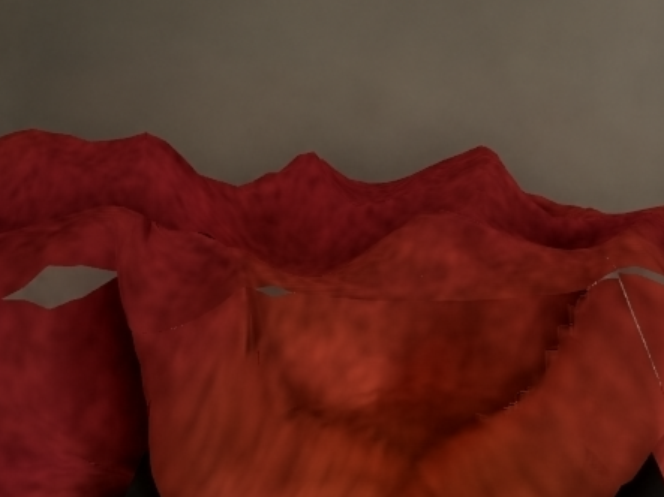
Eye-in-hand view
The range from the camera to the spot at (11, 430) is 10.9 cm.
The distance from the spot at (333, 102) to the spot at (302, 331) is 9.5 cm.
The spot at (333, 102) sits 19.6 cm from the camera.
